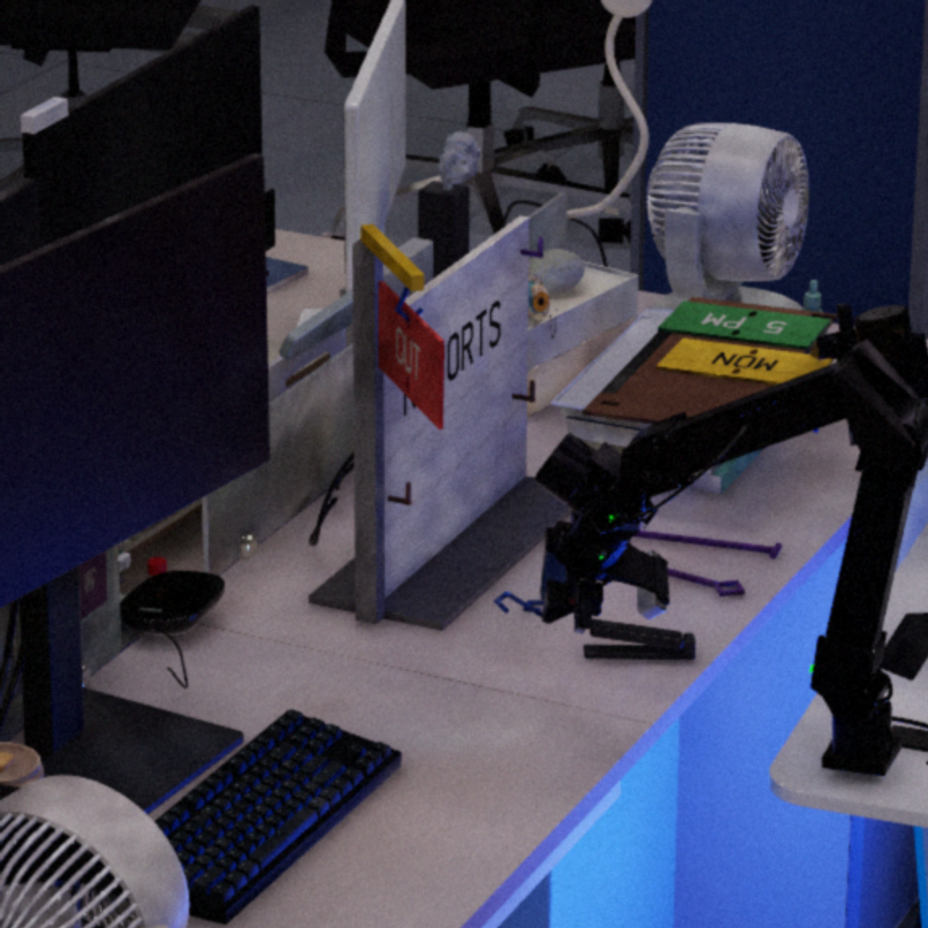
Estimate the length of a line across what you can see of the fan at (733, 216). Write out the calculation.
Physical size ≈ 21.3 cm
Endpoints: (646, 215), (806, 217)
Apparent size = √((806 - 646)² + (217 - 215)²) = 160 px
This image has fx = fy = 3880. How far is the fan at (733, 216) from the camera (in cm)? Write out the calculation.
Distance from the camera = focal length × physical size / apparent size = 3880 × 21.3 / 160 = 516.5 cm
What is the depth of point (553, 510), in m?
4.513
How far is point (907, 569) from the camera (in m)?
4.398
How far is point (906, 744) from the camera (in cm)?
399.3
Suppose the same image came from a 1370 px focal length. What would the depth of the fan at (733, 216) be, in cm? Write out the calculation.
Distance from the camera = focal length × physical size / apparent size = 1370 × 21.3 / 160 = 182.4 cm
